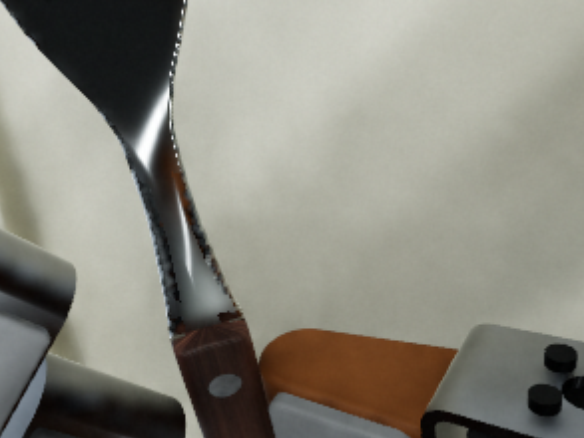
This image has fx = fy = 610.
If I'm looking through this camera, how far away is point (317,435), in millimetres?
about 97 millimetres
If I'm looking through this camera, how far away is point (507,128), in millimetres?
about 172 millimetres
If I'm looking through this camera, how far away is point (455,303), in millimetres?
about 187 millimetres
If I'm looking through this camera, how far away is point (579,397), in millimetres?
about 89 millimetres
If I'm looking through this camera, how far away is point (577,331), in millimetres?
about 192 millimetres
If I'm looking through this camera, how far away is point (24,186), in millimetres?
about 165 millimetres
